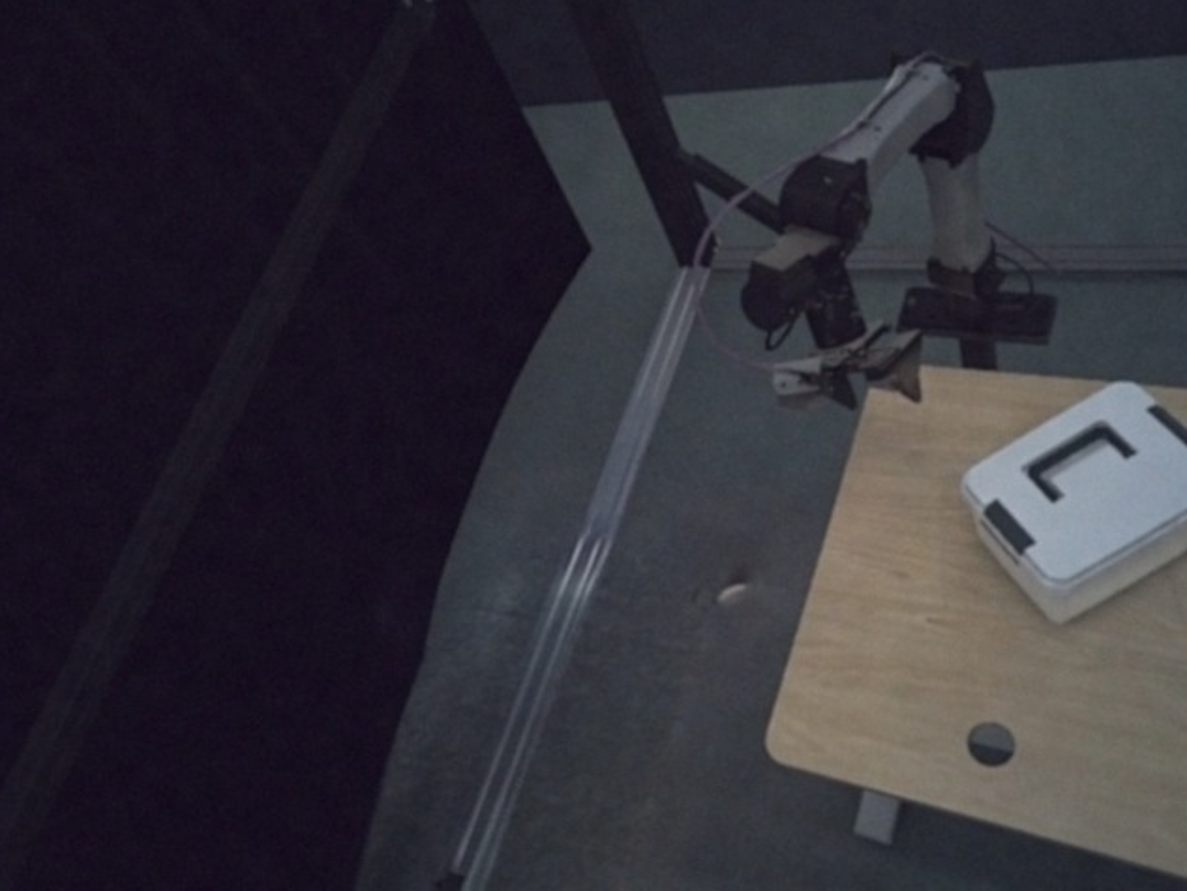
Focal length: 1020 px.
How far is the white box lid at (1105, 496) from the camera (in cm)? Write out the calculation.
Physical size: about 18.4 cm
Edges: (1057, 416), (1140, 554)
Apparent size = sqrt((1140 - 1057)^2 + (554 - 416)^2) = 161 px
Distance from the camera = focal length * physical size / apparent size = 1020 * 18.4 / 161 = 116.6 cm
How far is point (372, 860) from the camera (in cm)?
201.6
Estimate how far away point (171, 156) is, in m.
1.60
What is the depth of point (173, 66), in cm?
161.4
